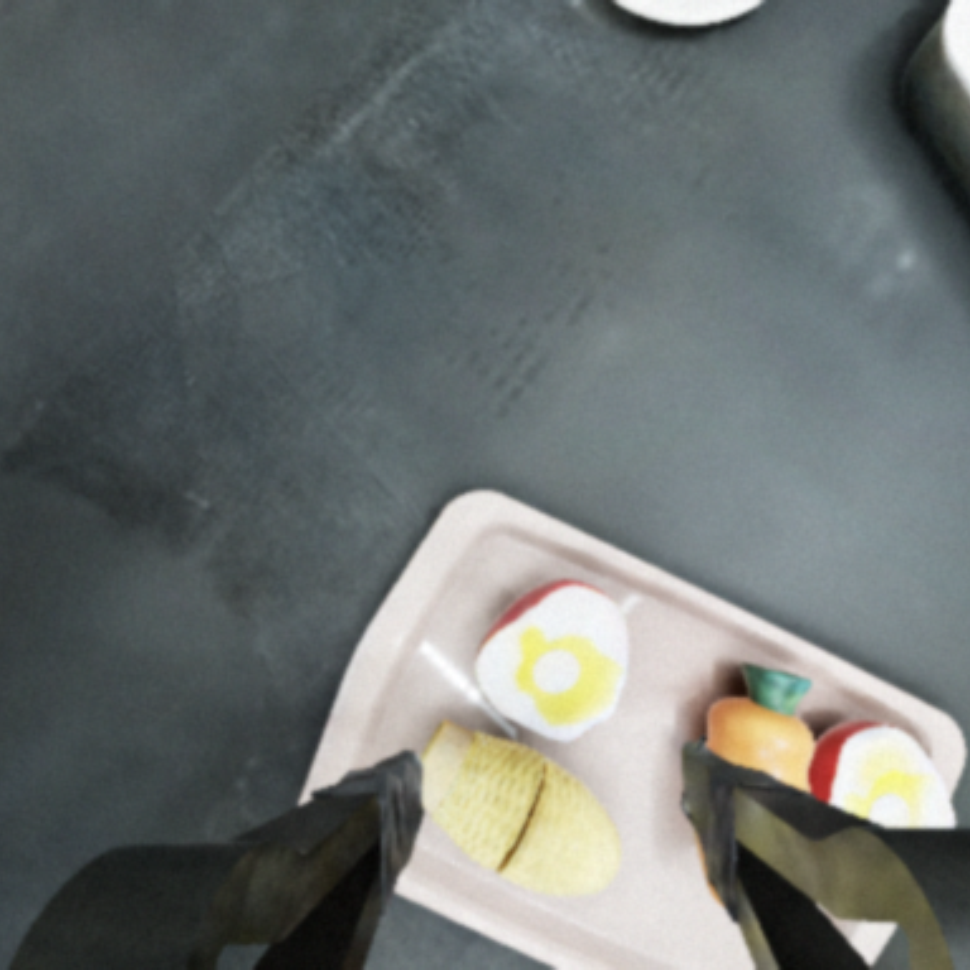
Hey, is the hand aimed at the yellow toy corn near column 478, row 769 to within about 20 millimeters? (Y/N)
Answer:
N
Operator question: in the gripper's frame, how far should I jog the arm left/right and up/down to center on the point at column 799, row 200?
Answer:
Move the gripper 94 millimeters right and 182 millimeters up.
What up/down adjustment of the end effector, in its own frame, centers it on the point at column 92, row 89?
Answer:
In the gripper frame, the vertical correction needed to align with the point at column 92, row 89 is 219 millimeters up.
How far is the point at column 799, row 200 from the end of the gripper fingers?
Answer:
I'd put it at 212 millimeters.
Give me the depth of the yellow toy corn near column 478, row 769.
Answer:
171 millimeters or so.
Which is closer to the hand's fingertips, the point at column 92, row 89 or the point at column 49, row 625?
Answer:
The point at column 49, row 625 is nearest.
